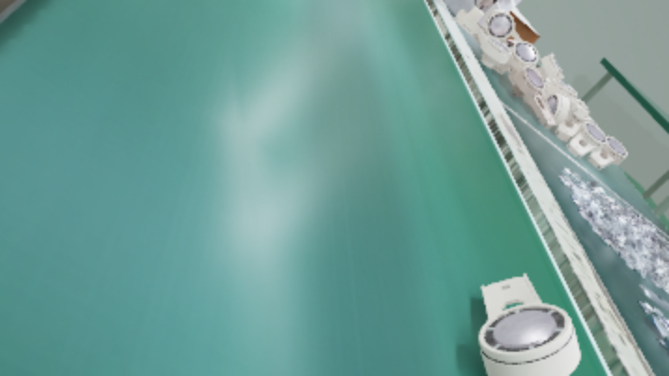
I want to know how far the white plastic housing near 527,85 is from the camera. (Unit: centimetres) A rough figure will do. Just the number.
104
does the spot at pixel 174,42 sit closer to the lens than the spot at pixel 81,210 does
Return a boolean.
False
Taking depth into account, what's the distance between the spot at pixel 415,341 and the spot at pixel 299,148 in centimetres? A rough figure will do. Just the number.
13
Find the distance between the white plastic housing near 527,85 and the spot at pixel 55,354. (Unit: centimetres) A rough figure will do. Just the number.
92
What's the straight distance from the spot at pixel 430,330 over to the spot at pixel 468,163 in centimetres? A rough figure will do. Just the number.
29
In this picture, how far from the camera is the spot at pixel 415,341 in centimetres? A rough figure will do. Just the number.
33
